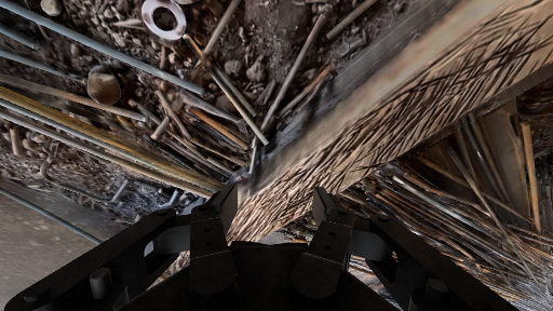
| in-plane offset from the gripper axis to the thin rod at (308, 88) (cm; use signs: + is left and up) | -3.5, 8.9 |
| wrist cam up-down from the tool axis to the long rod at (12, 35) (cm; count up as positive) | 13.4 |
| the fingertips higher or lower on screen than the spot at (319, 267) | higher |
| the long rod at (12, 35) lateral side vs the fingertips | left |
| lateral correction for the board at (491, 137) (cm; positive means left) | -27.5 |
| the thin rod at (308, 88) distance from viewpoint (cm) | 23.9 |
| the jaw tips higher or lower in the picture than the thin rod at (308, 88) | lower |
